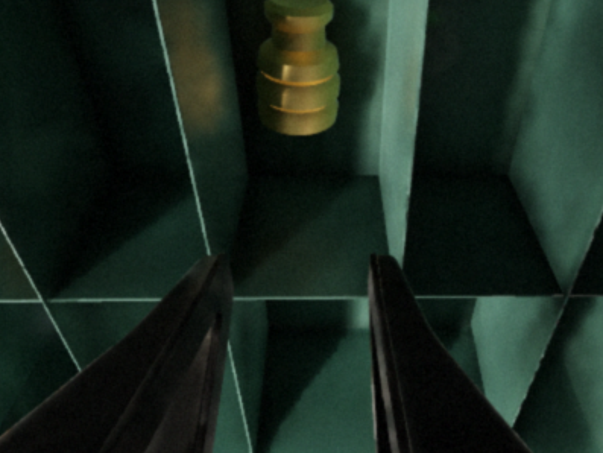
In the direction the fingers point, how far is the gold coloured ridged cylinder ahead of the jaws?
The gold coloured ridged cylinder is 6.7 cm ahead.

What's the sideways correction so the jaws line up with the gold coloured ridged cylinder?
It's 0.5 cm left.

